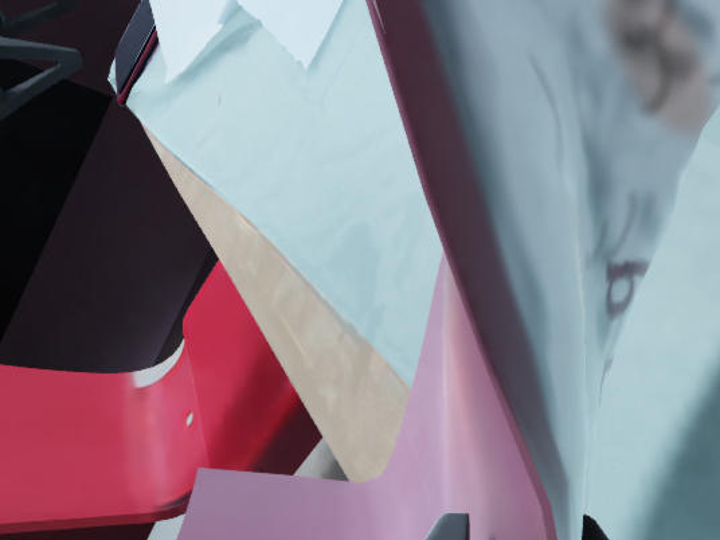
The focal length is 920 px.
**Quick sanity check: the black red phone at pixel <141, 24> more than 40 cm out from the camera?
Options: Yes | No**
Yes

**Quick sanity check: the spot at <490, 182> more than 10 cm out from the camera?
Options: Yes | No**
No

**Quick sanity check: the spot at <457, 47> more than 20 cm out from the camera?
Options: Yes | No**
No

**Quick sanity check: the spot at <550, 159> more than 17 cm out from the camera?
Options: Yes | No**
No

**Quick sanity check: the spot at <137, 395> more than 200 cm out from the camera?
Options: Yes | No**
No

